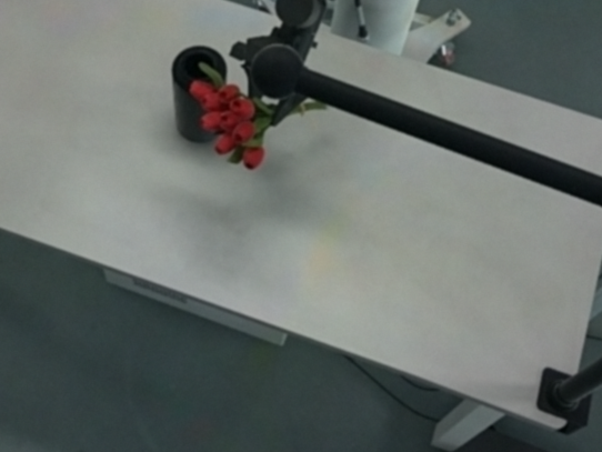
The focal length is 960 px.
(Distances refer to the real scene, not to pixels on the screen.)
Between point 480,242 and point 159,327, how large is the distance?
96.4 centimetres

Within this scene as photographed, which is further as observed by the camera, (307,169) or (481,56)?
(481,56)

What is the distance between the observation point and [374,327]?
5.370ft

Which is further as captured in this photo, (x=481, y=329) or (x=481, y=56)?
(x=481, y=56)

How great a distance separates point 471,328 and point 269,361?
81.7 cm

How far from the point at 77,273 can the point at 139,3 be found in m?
0.831

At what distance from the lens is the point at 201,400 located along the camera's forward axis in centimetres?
231.5

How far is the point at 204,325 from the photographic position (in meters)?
2.383

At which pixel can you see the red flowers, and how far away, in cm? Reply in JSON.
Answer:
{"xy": [238, 132], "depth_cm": 140.3}

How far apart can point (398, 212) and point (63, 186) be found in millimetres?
598

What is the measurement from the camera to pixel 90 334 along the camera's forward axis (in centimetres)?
234.9

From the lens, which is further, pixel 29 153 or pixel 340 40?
pixel 340 40

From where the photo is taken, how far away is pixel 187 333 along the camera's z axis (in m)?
2.372

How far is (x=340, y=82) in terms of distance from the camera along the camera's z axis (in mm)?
609

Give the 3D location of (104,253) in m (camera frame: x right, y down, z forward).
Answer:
(-0.339, 0.048, 1.643)

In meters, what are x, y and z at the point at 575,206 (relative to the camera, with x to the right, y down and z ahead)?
(0.493, -0.037, 1.754)

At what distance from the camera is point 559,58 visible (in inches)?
108.99

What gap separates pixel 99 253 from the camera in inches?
64.64
